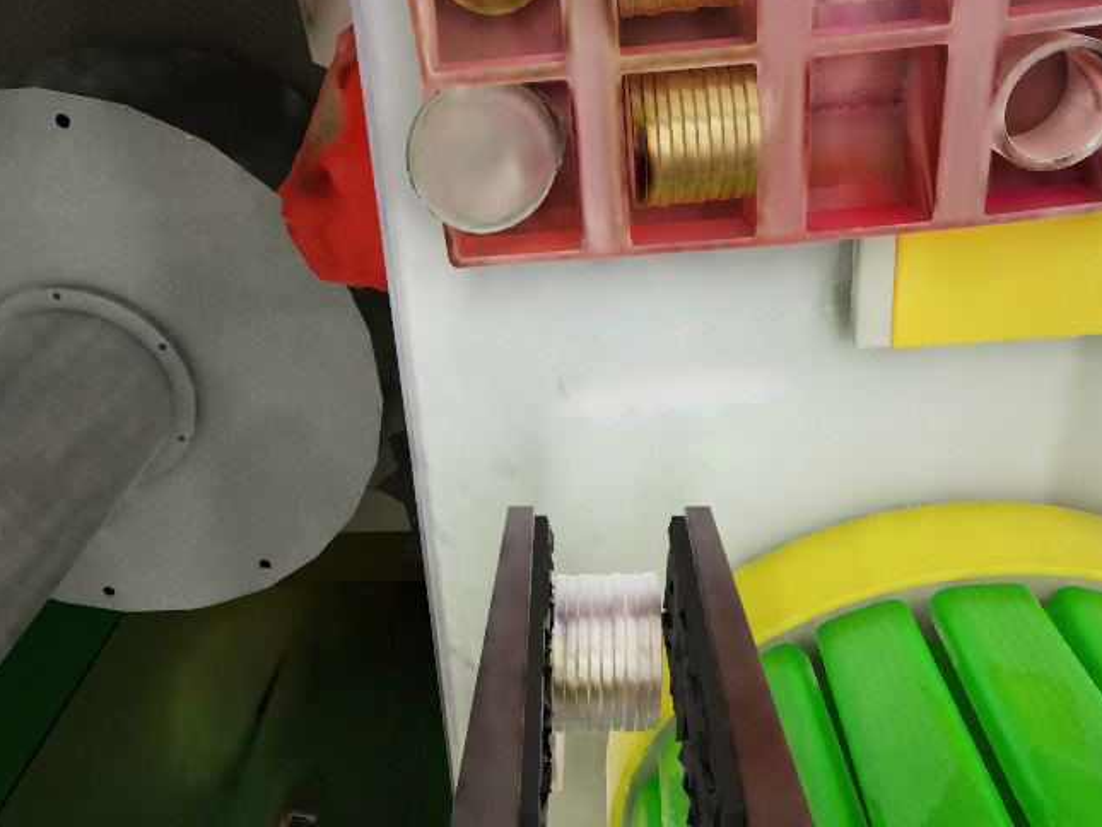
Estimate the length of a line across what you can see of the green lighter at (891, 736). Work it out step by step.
True span: about 2.0 cm
Opposite edges: (851, 756), (956, 706)
Span in the image = sqrt((956 - 851)^2 + (756 - 706)^2) = 116 px
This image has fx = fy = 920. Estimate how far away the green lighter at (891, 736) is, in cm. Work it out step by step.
Depth = focal length * true span / span in the image = 920 * 2.0 / 116 = 15.9 cm
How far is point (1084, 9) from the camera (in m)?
0.125
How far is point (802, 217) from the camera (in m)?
0.139
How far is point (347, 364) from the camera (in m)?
0.787
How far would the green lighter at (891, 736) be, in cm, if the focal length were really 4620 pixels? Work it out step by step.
Depth = focal length * true span / span in the image = 4620 * 2.0 / 116 = 79.7 cm
